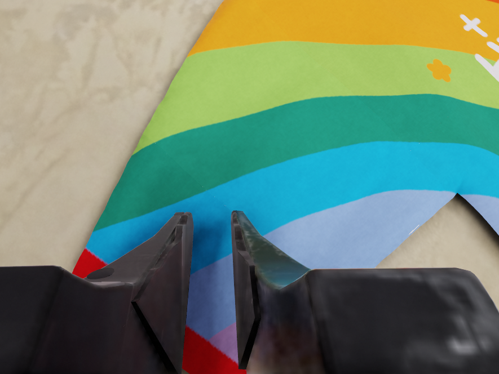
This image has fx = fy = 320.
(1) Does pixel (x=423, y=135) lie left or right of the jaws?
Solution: right
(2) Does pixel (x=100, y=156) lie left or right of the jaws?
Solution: left
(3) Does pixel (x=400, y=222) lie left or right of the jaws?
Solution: right
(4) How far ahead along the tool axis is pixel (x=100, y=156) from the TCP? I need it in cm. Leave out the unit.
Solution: 5.1
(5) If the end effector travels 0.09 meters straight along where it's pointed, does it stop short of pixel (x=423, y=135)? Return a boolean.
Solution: false
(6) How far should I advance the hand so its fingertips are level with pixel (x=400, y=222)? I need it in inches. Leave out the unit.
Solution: 0.4
